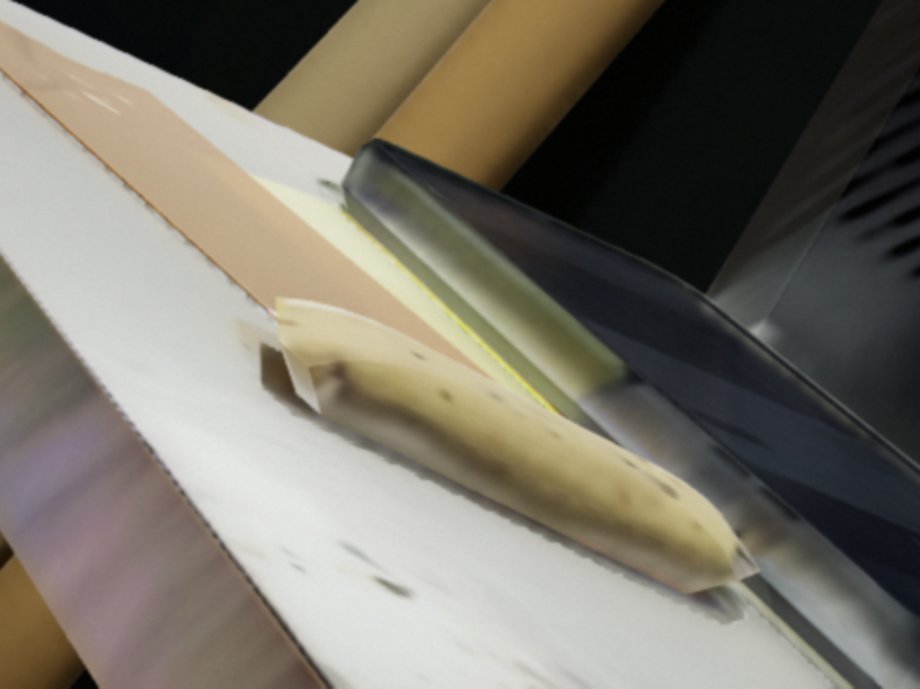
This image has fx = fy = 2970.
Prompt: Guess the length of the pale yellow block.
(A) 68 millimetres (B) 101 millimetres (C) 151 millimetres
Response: (A) 68 millimetres

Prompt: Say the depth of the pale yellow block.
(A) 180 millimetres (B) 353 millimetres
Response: (B) 353 millimetres

